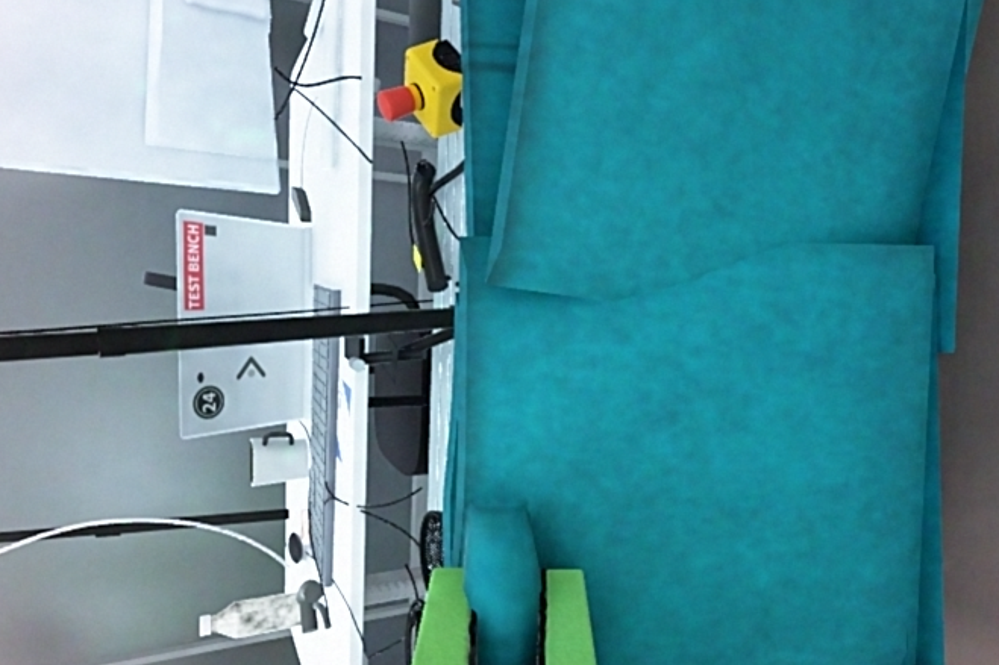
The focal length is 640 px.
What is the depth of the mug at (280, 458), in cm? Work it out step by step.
Real size: about 10.0 cm
Edge pixels: (250, 458), (308, 458)
Size in the image = 308 - 250 = 58 px
Distance from the camera = focal length * real size / size in the image = 640 * 10.0 / 58 = 110.3 cm
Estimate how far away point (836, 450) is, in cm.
11.3
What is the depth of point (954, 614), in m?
0.149
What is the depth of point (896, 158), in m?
0.116
